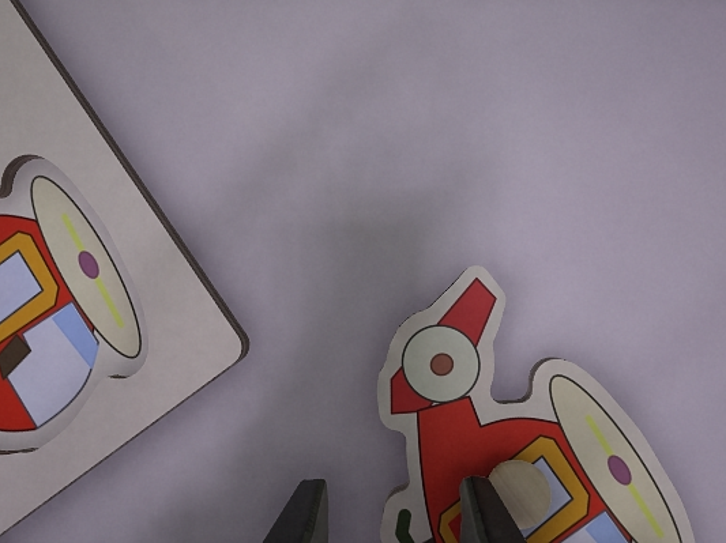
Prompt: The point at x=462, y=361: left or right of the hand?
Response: Right.

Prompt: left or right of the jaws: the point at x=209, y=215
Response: Left.

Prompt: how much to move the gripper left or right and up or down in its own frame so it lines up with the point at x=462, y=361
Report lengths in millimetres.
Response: 15 mm right, 20 mm up.

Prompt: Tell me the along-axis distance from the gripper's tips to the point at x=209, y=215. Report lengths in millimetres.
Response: 38 mm.

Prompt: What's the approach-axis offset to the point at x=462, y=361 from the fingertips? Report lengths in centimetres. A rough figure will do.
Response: 2 cm.

